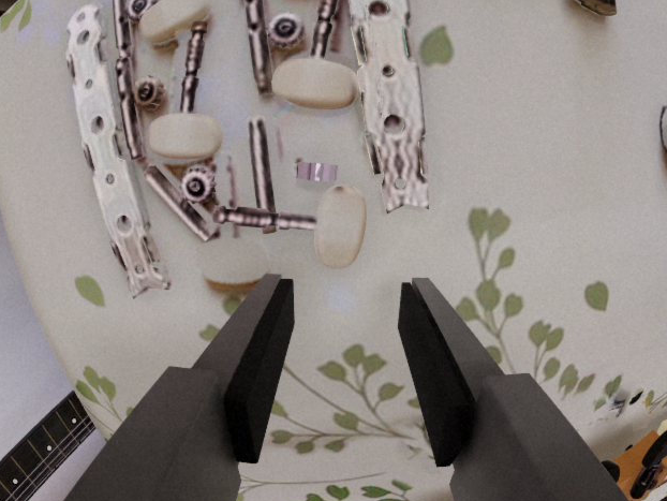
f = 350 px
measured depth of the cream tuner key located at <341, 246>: 95 mm
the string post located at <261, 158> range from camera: 92 mm
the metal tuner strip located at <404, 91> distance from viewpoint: 87 mm
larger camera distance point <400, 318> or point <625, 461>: point <625, 461>
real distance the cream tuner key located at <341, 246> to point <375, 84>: 46 mm
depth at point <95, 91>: 88 mm
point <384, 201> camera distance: 95 mm
